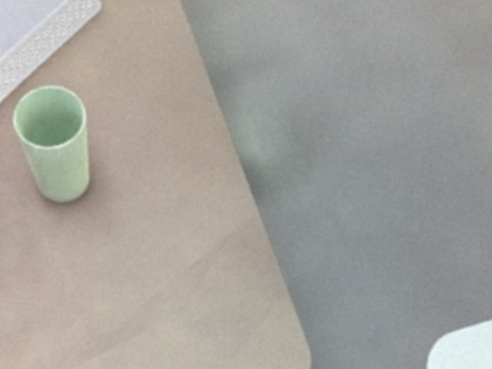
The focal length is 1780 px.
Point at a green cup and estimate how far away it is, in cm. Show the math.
Position in the image: (50, 130)
Opposite edges: (21, 146), (86, 141)
Span in pixels = √((86 − 21)² + (146 − 141)²) = 65 px
Actual span ≈ 8.0 cm
Depth = focal length × actual span / span in pixels = 1780 × 8.0 / 65 = 219.1 cm
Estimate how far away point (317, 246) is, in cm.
326.7
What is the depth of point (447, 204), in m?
3.30
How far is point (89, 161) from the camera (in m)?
2.31
